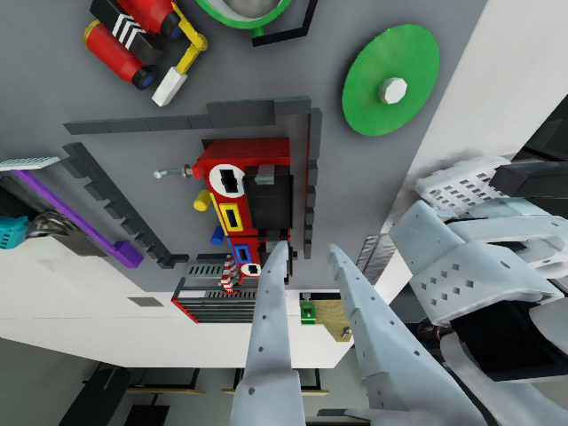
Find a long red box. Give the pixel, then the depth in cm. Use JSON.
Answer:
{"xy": [260, 203], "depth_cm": 13.3}

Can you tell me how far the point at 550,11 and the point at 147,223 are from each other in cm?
35.9

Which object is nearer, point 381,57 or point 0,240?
point 381,57

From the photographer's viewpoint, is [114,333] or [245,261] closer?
[245,261]

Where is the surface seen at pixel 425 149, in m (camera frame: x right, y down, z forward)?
(0.122, -0.055, 0.148)

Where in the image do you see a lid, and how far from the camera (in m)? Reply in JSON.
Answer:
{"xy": [385, 63], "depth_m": 0.103}

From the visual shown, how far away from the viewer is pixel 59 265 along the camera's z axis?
277mm

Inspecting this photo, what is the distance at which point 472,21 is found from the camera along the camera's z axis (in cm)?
9.8

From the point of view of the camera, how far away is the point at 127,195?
18.2 cm

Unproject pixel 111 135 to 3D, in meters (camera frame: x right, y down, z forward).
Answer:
(-0.143, -0.064, 0.142)

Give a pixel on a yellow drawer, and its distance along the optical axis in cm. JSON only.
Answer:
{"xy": [204, 201], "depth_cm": 15.4}

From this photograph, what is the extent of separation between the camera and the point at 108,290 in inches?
13.20

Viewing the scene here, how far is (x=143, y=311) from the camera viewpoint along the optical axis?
40.9cm

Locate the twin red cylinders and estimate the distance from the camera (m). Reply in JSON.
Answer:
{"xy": [131, 25], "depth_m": 0.084}

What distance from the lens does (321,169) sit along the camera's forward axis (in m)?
0.160

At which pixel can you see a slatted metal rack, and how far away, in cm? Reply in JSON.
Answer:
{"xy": [206, 309], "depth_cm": 24.0}

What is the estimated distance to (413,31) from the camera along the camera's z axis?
0.310 ft

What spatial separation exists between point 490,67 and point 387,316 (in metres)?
0.172

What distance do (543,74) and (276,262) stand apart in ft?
0.704

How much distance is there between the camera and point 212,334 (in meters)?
0.524

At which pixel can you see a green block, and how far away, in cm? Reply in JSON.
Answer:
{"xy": [311, 318], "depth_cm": 27.5}

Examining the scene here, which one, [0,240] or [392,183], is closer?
[392,183]

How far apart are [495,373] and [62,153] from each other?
333 mm
